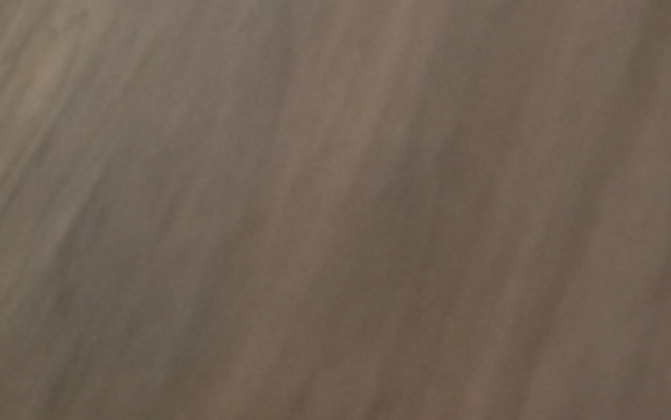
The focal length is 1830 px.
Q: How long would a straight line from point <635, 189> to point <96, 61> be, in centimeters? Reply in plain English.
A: Somewhere around 30.7 cm.
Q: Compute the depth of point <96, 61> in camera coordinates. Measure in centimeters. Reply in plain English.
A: The camera is 84.0 cm from point <96, 61>.
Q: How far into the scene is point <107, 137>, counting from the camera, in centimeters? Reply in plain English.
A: Depth: 79.6 cm.
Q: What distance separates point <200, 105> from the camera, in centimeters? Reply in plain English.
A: Estimated at 77.9 cm.
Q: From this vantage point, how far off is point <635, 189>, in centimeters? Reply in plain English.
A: About 62.6 cm.
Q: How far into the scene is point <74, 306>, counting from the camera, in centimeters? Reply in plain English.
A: I'd say 73.0 cm.
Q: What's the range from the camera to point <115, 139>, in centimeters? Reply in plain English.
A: 79.2 cm.
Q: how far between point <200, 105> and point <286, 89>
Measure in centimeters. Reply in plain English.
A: It comes to 4.4 cm.
